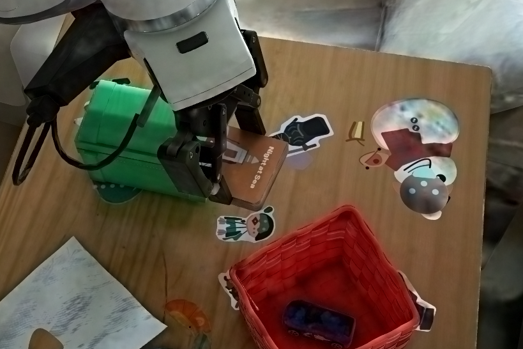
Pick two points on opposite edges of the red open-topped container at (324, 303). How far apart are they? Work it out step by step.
Real size ≈ 13.9 cm
Endpoints: (254, 341), (393, 267)
Apparent size = √((393 - 254)² + (341 - 267)²) = 157 px
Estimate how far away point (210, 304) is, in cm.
83.9
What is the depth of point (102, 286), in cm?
85.1
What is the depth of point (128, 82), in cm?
98.2
